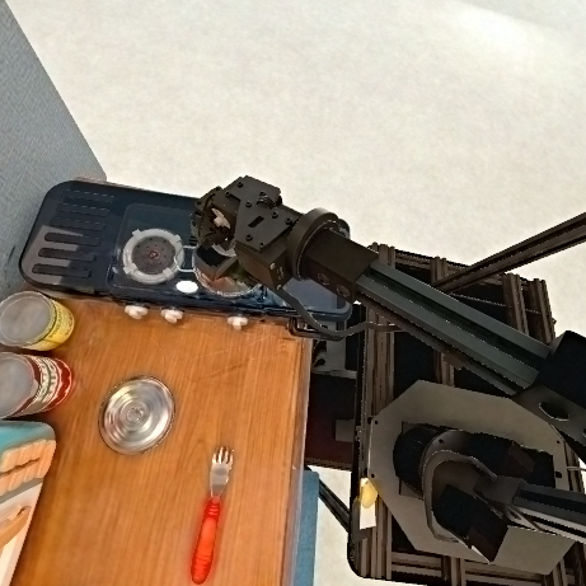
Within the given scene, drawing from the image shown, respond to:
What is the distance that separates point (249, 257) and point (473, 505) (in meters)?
0.326

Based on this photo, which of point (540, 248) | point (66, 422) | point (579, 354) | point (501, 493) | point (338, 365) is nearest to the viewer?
point (579, 354)

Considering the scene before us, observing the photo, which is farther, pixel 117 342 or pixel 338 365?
pixel 338 365

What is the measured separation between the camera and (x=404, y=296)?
162mm

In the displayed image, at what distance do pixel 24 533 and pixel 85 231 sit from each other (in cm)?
35.5

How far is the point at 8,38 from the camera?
11.61 inches

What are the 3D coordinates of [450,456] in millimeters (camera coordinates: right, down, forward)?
(160, 166, 335)

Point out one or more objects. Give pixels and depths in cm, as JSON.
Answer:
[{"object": "yellow pineapple can", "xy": [47, 319], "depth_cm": 34.2}, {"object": "fork", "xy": [209, 520], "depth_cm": 36.4}, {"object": "tomato sauce can", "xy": [22, 380], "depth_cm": 30.0}, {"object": "silver pot lid", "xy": [120, 427], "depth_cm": 36.4}]

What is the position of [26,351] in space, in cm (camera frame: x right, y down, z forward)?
(-35.9, 7.3, 37.0)

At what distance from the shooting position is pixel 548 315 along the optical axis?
0.568m

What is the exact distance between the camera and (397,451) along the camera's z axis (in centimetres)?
42.0

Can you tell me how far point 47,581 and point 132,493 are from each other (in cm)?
10.8

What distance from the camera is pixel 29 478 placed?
0.985 ft

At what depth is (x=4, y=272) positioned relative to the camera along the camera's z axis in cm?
36.1

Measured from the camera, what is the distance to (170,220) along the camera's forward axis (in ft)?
1.381

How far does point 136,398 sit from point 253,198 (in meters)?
0.321

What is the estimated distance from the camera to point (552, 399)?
0.411 ft

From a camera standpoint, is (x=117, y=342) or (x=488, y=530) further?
(x=117, y=342)
